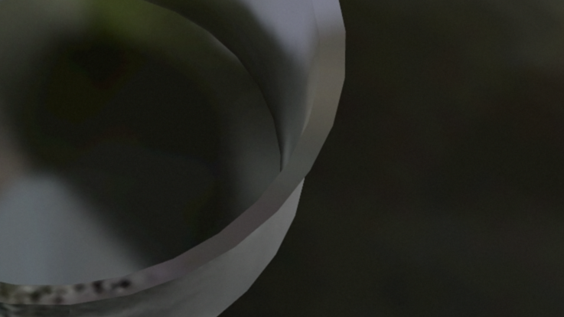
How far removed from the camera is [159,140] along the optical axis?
2.243 feet

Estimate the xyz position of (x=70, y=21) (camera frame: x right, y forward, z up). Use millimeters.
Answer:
(-57, 700, 37)

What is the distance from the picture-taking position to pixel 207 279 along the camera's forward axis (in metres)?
0.621

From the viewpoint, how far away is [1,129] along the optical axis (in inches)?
26.90

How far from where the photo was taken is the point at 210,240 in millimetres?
603

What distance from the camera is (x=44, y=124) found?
26.98 inches

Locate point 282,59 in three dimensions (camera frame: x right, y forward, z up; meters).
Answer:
(0.000, 0.670, 0.026)

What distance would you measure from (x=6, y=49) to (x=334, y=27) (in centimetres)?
10.5

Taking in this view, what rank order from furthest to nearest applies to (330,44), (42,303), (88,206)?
(88,206), (330,44), (42,303)

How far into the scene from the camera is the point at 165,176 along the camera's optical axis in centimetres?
67.8

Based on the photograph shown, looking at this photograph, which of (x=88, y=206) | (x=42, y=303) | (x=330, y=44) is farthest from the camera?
(x=88, y=206)

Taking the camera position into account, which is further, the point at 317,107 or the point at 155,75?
the point at 155,75

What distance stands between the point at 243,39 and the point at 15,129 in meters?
0.065

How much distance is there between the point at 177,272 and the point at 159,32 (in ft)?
0.390

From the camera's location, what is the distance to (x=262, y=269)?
25.62 inches

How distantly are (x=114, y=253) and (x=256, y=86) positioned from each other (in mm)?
62

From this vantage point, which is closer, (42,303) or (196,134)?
(42,303)

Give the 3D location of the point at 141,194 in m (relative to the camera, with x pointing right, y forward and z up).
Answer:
(-0.036, 0.675, -0.009)

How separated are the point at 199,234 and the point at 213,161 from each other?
0.87 inches

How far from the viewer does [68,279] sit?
661 millimetres

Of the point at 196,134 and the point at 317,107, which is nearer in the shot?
the point at 317,107

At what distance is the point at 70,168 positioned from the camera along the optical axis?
0.680 m

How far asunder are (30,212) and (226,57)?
0.069 metres
